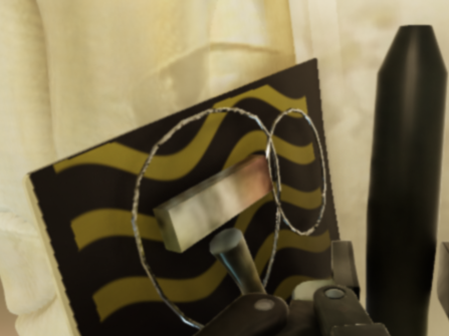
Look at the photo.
How much should the hand move in the plane perpendicular to the gripper's axis to point right at the spot at pixel column 299, row 70? A rough figure will do. Say it as you would aloud.
Answer:
Three centimetres left, seven centimetres up.
my fingertips and the spot at pixel column 302, row 84, less than 3 centimetres apart? True or false?
Answer:
False.
How far am I from the spot at pixel column 321, row 233, measured at the fingertips? A rough figure will do. Say it as you would aloud.
Answer:
Three centimetres.
distance camera the spot at pixel column 299, row 70
A rough figure will do. Say it as you would aloud.
Answer:
Sixteen centimetres.
